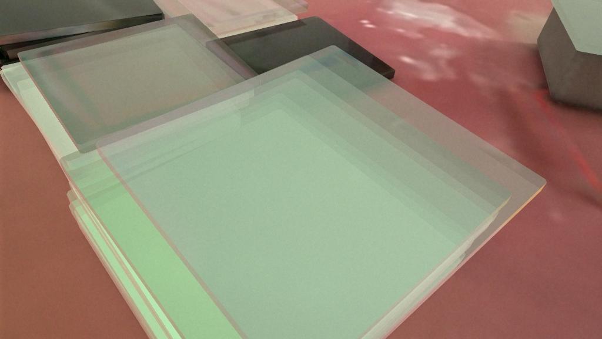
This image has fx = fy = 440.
what depth is the greenish glass square seen at (x=100, y=195) at
Roughly is fine. Reply in plain English.
Answer:
The depth of the greenish glass square seen at (x=100, y=195) is 9 cm.
The spot at pixel (x=420, y=45) is how far from the camera? Roughly is fine. Reply in plain English.
Answer:
From the lens, the spot at pixel (x=420, y=45) is about 19 cm away.
Quick one: depth of the spot at pixel (x=9, y=329)? Roughly is fine. Reply in plain English.
Answer:
From the lens, the spot at pixel (x=9, y=329) is about 9 cm away.
If you measured straight from the spot at pixel (x=555, y=222) to the spot at pixel (x=420, y=45) with a ruler, what would you get? Roughly is fine. Reply in plain English.
Answer:
distance from the spot at pixel (x=555, y=222) to the spot at pixel (x=420, y=45) is roughly 10 cm
How far from the camera would you say the spot at pixel (x=555, y=222) is? Roughly is fine. Reply in plain English.
Answer:
Along the camera's viewing axis, the spot at pixel (x=555, y=222) is 12 cm out.
Range to the spot at pixel (x=539, y=134)? Roughly is fine. Reply in plain English.
Answer:
The camera sees the spot at pixel (x=539, y=134) at a depth of 15 cm.
For this image, determine the depth of the spot at pixel (x=574, y=52). Roughly is fine. Reply in plain English.
Answer:
The depth at the spot at pixel (x=574, y=52) is 15 cm.
